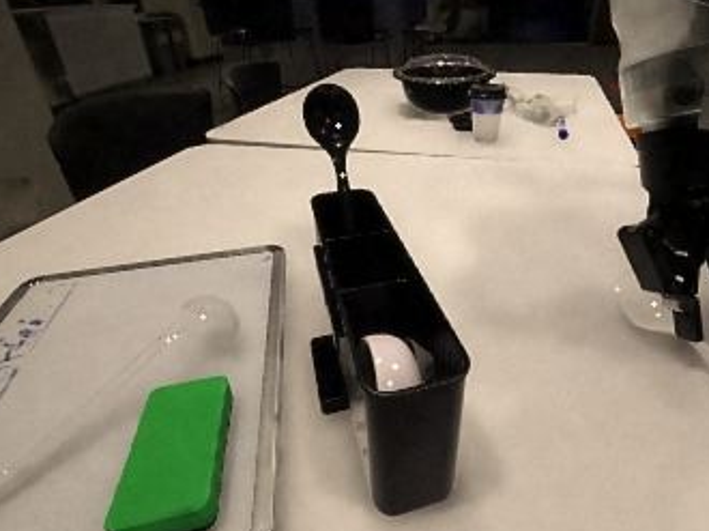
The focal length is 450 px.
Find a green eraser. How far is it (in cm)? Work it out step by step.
Pixel: (196, 415)
Opposite edges: (129, 457), (223, 470)
Apparent size = √((223 - 129)² + (470 - 457)²) = 95 px
Actual size ≈ 5.9 cm
Distance = focal length × actual size / apparent size = 450 × 5.9 / 95 = 27.9 cm
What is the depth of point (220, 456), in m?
0.29
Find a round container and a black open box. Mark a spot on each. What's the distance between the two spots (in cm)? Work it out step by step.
Round container: at (413, 67), depth ≈ 107.6 cm
Black open box: at (394, 291), depth ≈ 31.8 cm
Difference across the image ≈ 41.4 cm
Depth difference = 107.6 - 31.8 = 75.8 cm
Distance = √(difference across the image² + depth difference²) = √(41.4² + 75.8²) = 86.4 cm
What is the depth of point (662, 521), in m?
0.28
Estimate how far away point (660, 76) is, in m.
0.34
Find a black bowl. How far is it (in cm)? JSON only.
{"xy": [422, 95], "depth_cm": 107.5}
